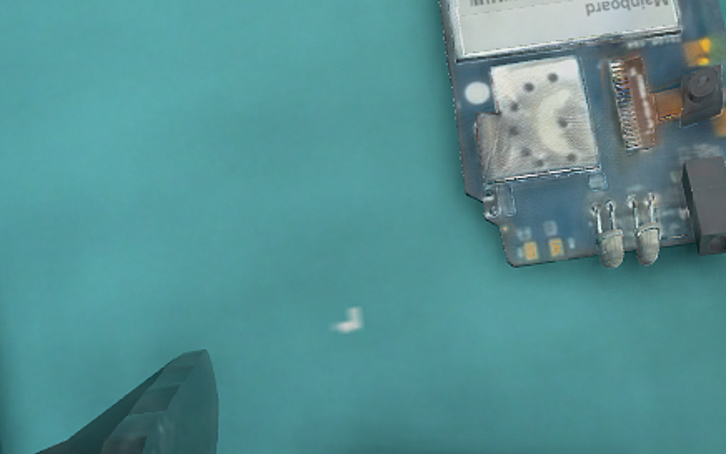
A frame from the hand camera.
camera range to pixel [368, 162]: 22 cm
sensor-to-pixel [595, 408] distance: 20 cm
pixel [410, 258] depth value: 21 cm
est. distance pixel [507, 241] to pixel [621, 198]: 2 cm
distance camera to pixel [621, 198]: 21 cm
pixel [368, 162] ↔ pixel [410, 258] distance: 2 cm
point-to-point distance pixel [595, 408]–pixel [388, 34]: 8 cm
